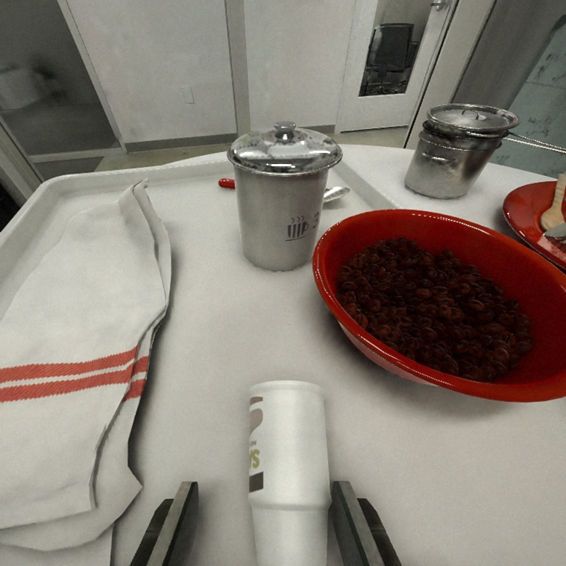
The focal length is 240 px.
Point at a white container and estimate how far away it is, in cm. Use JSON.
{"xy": [281, 444], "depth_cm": 11.1}
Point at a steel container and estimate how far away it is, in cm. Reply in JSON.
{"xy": [431, 169], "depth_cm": 32.4}
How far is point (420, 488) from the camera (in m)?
0.130
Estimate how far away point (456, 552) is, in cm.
11.4
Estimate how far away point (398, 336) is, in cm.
16.2
